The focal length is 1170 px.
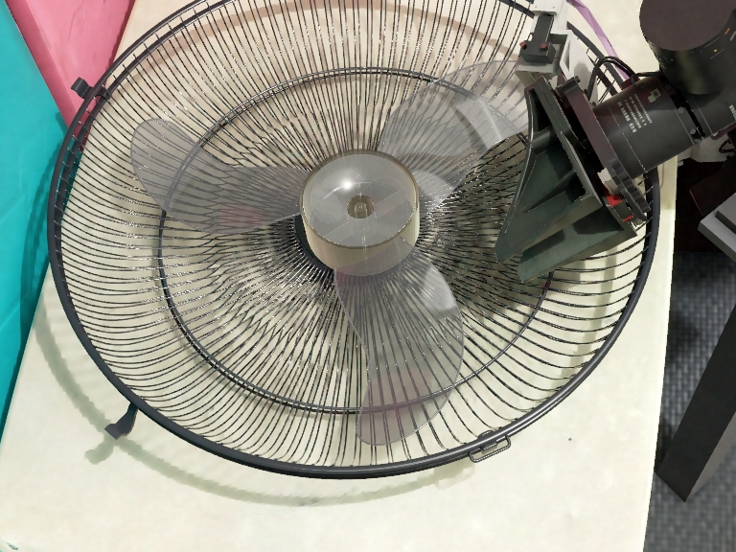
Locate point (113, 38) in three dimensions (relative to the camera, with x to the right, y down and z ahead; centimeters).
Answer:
(-24.4, -22.7, 113.5)

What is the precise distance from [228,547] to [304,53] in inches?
17.57

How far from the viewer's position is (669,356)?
1.66 meters

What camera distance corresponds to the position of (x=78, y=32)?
1.04 metres

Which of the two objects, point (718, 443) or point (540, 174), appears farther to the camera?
point (718, 443)

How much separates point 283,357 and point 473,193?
0.651 ft

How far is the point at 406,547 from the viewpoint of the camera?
0.82 meters

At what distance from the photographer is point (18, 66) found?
0.93 m

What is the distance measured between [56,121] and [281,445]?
0.37 metres

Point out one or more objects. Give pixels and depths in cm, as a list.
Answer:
- black wire grille (92, 354): 82.0 cm
- translucent fan blade (397, 299): 84.8 cm

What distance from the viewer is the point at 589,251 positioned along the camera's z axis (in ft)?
2.68

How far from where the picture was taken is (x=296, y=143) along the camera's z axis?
99.8 cm

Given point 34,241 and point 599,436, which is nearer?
point 599,436

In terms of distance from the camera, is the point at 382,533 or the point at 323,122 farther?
the point at 323,122

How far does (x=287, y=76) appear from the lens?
103.4cm

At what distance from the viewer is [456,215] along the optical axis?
3.013ft

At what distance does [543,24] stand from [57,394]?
0.46 meters

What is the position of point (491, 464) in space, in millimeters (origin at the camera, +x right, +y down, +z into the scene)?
(89, 137, 850)
